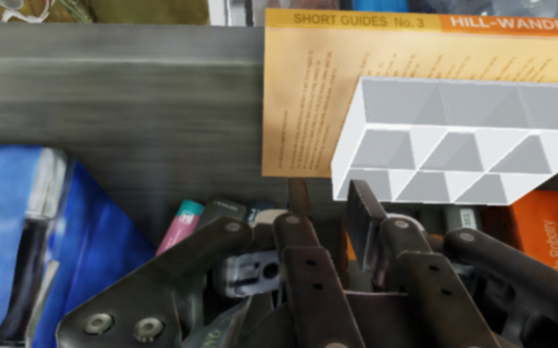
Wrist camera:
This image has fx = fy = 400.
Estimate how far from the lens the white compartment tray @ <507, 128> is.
Somewhere near 0.185 m.

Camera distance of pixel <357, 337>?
0.074 m.

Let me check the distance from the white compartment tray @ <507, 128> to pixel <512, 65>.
Estimated: 0.031 m.

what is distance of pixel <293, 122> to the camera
Depth: 0.232 m.

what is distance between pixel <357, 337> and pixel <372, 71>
Best guess: 0.147 m.

